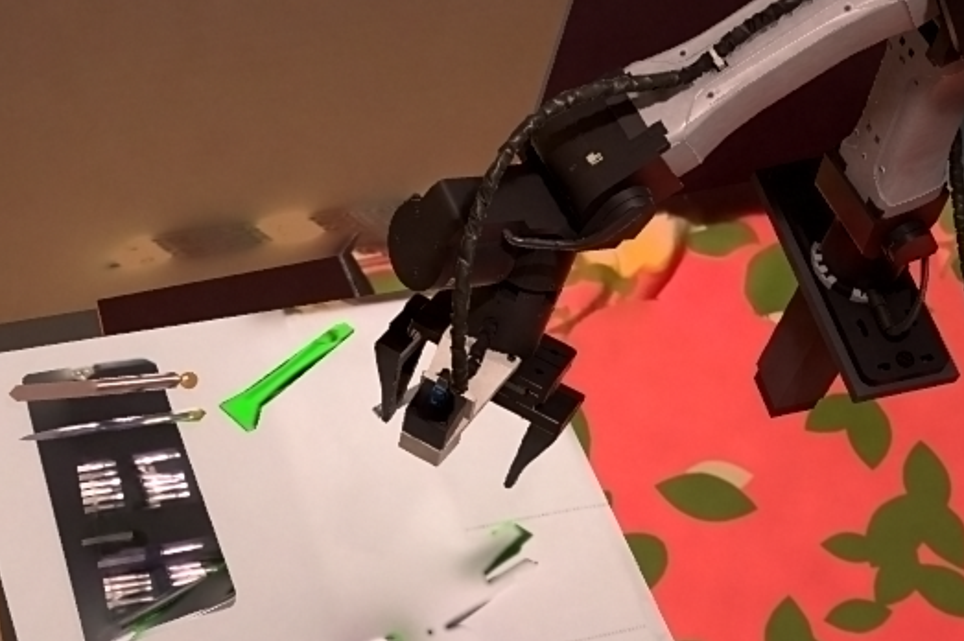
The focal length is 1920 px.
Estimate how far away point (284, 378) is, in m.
1.451
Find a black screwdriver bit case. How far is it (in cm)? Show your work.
Position in the image: (157, 564)
Endpoints: (61, 548), (208, 513)
Apparent span = √((208 − 61)² + (548 − 513)²) = 151 px
True span ≈ 10.7 cm
Depth = focal length × true span / apparent span = 1920 × 10.7 / 151 = 136.1 cm
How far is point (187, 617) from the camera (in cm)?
134.2
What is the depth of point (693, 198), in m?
1.783
